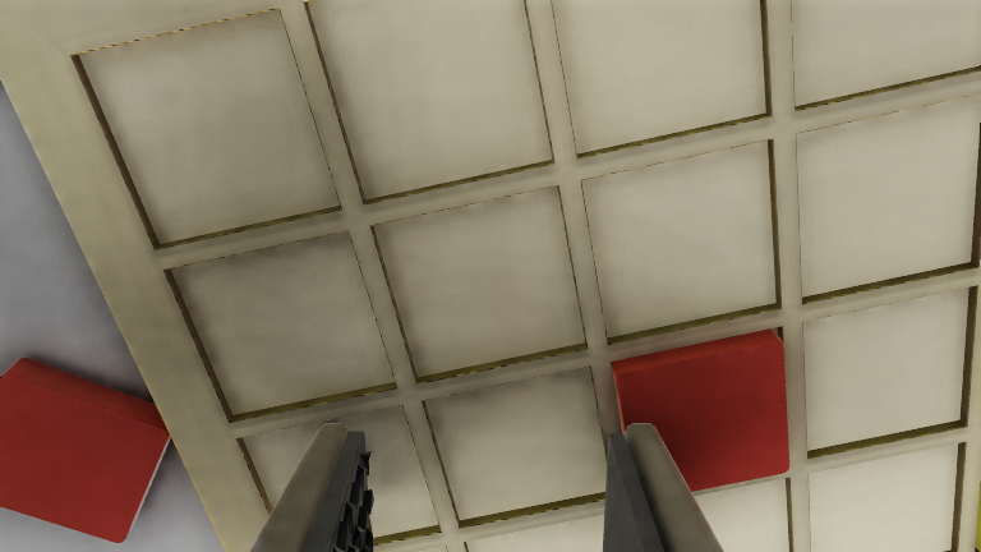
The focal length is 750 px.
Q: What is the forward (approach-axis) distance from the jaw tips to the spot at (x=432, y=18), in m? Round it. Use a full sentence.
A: Counting only the direction the gripper points, the spot at (x=432, y=18) is ahead of the jaw tips by 0.01 metres.
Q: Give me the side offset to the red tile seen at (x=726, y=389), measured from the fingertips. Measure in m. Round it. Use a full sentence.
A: The TCP must translate sideways to align with the red tile seen at (x=726, y=389), by 0.04 metres to the right.
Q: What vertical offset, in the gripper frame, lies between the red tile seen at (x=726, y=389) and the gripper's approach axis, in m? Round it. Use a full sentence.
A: In the eye-in-hand camera, the up/down gap between the gripper's aim and the red tile seen at (x=726, y=389) is 0.01 metres up.
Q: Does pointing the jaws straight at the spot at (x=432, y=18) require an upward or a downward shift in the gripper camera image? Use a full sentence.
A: For pointing at the spot at (x=432, y=18), the required shift in the wrist image is up.
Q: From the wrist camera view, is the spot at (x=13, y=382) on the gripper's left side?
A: yes
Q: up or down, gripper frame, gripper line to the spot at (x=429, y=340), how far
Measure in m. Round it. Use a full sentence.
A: In the gripper's frame, the spot at (x=429, y=340) sits relative to its pointing line, up or down, at 0.02 metres up.
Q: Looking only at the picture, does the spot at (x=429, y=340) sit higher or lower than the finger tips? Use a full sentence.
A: The spot at (x=429, y=340) is higher in the picture.
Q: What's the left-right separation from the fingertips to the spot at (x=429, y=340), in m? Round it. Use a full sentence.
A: The left/right gap between the gripper fingers and the spot at (x=429, y=340) measures 0.01 metres to the left.
